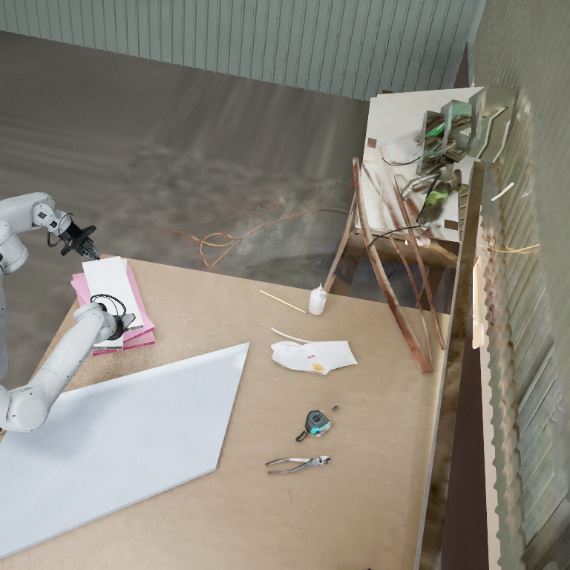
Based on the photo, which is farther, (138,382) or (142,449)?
(138,382)

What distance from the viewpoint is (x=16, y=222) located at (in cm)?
230.5

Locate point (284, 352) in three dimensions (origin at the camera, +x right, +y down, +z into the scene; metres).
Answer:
(-0.001, 0.222, 2.436)

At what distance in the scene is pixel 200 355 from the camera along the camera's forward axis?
2.37m

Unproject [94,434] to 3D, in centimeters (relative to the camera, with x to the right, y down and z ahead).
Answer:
(-54.7, 43.0, 211.7)

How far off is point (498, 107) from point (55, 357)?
212.2cm

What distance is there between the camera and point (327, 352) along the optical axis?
2.45 m

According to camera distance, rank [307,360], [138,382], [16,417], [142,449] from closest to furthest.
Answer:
[16,417]
[142,449]
[138,382]
[307,360]

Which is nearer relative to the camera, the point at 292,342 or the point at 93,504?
the point at 93,504

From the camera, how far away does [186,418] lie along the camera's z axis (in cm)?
219.3

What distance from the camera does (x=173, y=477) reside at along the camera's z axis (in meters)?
2.05

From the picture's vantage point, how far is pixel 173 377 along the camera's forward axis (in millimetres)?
2299

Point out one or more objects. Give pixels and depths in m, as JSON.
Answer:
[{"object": "thin red brown stick", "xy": [405, 263], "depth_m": 2.800}, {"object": "machine", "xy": [462, 120], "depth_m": 3.239}, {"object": "white paper", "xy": [315, 357], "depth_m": 2.437}, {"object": "long red brown stick", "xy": [384, 285], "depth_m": 2.710}]

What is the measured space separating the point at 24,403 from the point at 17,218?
712 mm

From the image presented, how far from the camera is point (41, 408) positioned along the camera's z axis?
6.113 ft

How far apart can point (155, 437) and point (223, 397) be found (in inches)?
9.75

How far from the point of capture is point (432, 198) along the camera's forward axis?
3.08 m

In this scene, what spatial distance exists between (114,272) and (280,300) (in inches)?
22.94
